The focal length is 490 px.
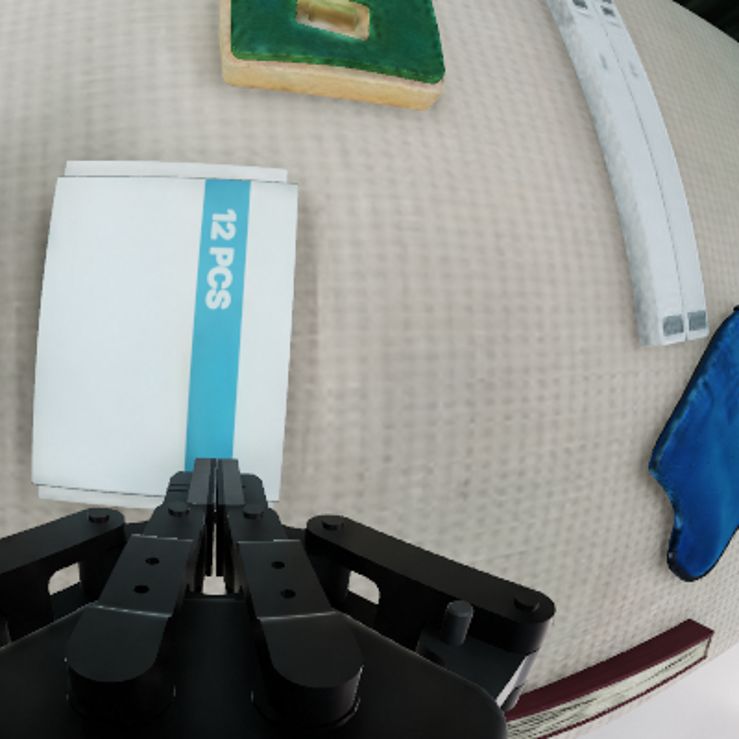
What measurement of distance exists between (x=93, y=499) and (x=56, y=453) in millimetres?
23

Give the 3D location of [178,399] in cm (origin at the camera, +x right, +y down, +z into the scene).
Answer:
(-6.8, 1.2, 16.8)

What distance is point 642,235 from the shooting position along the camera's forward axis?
26.7 centimetres

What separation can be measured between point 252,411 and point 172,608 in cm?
11.6

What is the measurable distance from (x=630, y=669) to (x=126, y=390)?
0.358 metres

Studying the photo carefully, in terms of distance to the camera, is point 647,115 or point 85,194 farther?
point 647,115

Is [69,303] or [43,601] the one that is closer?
[43,601]

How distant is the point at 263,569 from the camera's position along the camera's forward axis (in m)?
0.080

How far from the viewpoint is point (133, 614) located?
0.058m

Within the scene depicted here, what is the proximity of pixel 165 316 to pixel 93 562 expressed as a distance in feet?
0.329

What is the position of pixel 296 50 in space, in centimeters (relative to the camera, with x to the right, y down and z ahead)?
(-2.5, -14.2, 18.8)

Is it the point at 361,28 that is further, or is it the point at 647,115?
the point at 647,115

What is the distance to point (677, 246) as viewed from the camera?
0.276 metres

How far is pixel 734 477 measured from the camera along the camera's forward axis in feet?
0.945

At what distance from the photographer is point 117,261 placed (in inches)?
6.32

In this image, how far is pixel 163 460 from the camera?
0.548 ft

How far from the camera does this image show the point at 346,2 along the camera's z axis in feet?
0.648

